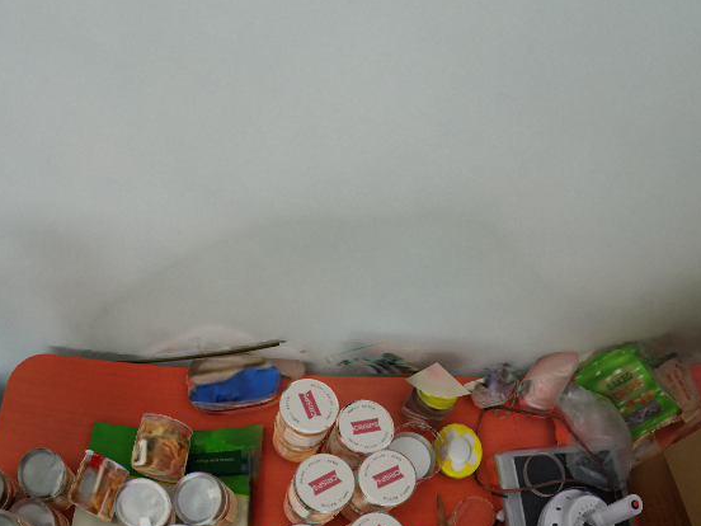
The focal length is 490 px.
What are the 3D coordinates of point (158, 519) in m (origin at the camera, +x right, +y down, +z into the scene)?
(-0.269, 0.361, 0.592)

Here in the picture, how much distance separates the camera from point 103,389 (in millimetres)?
792

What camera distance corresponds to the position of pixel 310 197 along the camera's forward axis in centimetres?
59.7

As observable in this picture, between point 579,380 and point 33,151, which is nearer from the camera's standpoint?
point 33,151

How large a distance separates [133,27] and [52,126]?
0.539 feet

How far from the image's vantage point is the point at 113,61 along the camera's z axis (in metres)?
0.43

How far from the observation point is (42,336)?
79.8 cm

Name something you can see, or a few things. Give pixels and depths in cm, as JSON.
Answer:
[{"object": "foil topped jar", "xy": [188, 501], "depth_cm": 62.4}, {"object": "green snack bag", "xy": [636, 390], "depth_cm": 92.5}]

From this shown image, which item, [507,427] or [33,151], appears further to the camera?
[507,427]

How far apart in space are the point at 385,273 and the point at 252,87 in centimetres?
35.3

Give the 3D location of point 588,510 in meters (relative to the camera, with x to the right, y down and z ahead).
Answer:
(0.413, 0.427, 0.709)

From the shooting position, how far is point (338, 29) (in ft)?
1.42

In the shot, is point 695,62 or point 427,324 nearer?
point 695,62

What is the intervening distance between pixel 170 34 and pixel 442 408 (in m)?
0.71

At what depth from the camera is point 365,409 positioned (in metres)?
0.71

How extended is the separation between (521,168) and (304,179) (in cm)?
26.9

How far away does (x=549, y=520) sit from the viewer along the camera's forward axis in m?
0.73

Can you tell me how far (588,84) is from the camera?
1.605 ft
